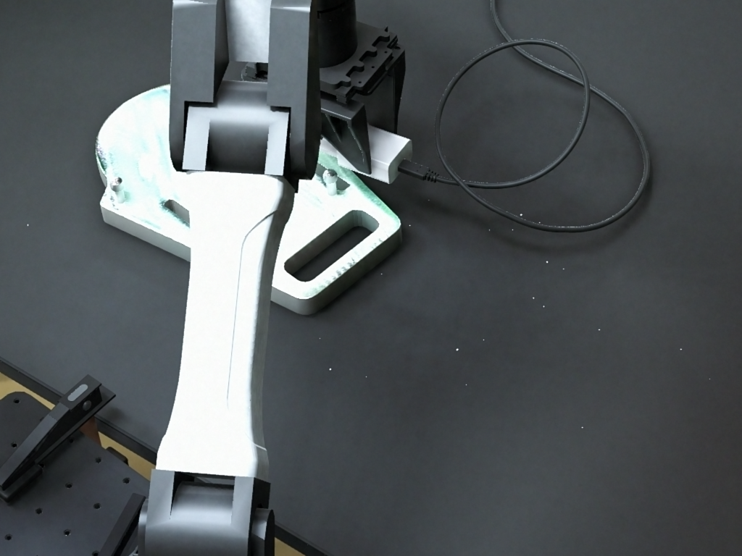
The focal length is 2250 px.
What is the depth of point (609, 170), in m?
1.865
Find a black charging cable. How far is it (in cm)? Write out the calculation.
Pixel: (427, 172)
Edges: (500, 215), (583, 66)
Size in pixels = √((583 − 500)² + (215 − 66)²) = 171 px
True size ≈ 13.9 cm
Distance from the camera = focal length × true size / size in pixels = 2250 × 13.9 / 171 = 182.9 cm
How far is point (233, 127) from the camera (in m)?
1.447
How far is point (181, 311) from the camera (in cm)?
178.9
